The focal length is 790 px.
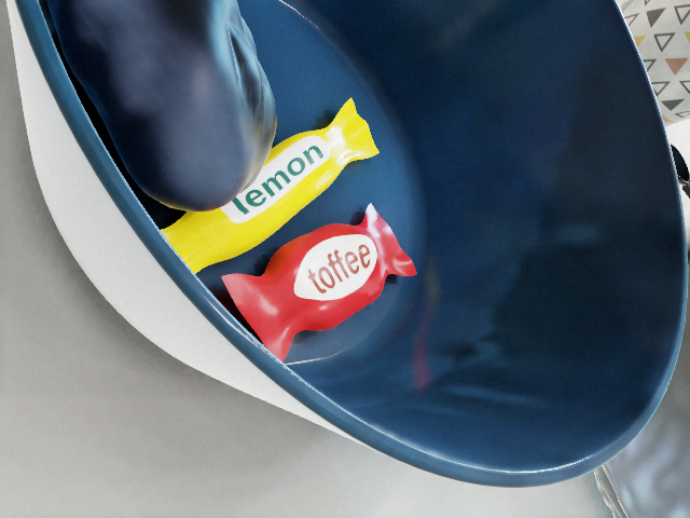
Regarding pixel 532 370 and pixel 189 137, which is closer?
pixel 189 137

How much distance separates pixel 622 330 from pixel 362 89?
10.6 centimetres

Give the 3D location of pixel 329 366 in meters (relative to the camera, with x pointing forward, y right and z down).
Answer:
(0.192, -0.004, 0.026)

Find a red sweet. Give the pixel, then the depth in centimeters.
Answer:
[274, 303], 17.8 centimeters

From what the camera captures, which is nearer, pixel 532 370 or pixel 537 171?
pixel 532 370

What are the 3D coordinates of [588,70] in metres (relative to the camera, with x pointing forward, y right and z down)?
(0.220, 0.068, -0.053)

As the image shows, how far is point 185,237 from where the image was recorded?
0.169m

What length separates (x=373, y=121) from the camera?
0.774ft

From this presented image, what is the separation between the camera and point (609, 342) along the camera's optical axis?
0.180 m

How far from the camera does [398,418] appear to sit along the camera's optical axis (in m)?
0.156

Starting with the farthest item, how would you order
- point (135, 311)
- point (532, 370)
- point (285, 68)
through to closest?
1. point (285, 68)
2. point (532, 370)
3. point (135, 311)

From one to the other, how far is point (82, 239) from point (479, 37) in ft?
0.466

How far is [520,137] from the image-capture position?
0.226m

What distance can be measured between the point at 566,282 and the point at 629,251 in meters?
0.017

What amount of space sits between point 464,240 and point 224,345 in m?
0.133

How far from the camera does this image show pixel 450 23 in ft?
0.754

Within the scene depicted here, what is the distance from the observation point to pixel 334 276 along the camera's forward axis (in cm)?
19.0

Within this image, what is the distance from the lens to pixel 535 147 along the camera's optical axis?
8.82 inches
